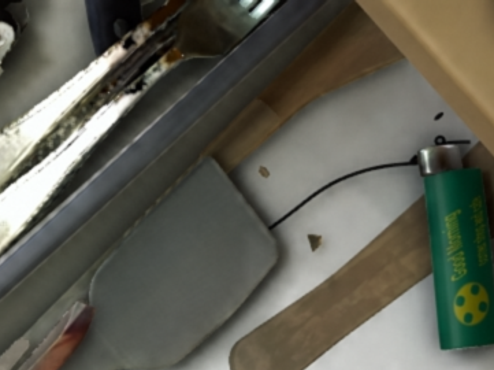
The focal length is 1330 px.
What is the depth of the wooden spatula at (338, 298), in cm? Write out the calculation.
Physical size ≈ 2.4 cm
Endpoints: (325, 281), (360, 325)
Apparent size = sqrt((360 - 325)^2 + (325 - 281)^2) = 56 px
Depth = focal length * physical size / apparent size = 1330 * 2.4 / 56 = 57.0 cm
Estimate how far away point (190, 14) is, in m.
0.565
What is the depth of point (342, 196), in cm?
57.5
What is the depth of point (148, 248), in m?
0.570
